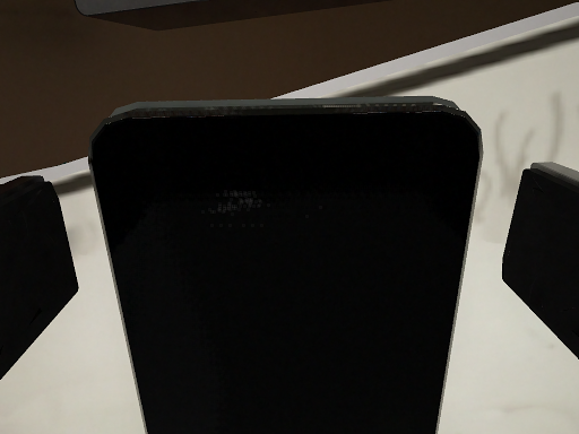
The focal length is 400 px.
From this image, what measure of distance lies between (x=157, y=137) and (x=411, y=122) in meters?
0.046

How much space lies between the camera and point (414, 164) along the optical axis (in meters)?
0.075

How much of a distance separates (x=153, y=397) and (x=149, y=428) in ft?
0.035

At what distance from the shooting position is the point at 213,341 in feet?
0.294

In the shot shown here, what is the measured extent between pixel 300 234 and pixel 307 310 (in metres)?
0.018

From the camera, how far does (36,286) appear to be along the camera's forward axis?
6.9cm

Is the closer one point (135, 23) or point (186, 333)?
point (186, 333)

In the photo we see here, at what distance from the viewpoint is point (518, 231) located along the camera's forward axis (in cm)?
7.6

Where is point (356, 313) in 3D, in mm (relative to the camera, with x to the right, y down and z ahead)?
(15, 21, 87)

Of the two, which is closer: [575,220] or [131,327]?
[575,220]

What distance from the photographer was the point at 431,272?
0.274 feet

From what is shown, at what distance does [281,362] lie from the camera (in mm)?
92

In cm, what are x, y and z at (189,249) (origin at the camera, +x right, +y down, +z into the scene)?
(-2.0, 0.7, 8.1)

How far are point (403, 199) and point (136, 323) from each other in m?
0.063

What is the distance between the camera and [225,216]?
0.078 meters

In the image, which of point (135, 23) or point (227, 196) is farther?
point (135, 23)

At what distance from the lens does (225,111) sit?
0.072 meters
